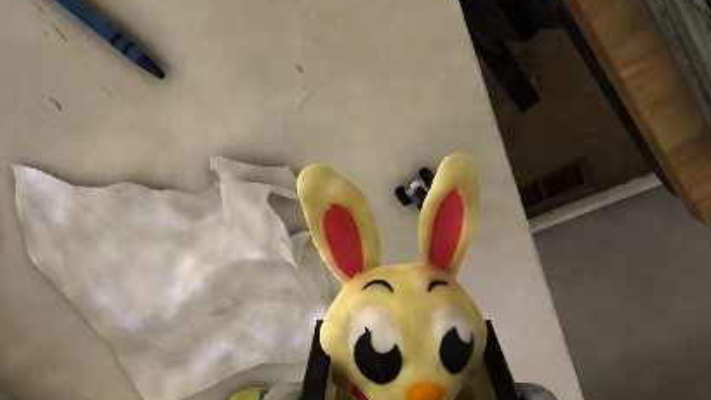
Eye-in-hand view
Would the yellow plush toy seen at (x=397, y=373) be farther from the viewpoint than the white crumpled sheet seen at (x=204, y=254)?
no

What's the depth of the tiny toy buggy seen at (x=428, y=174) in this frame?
207 millimetres

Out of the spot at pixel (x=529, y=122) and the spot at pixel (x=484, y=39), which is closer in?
the spot at pixel (x=484, y=39)

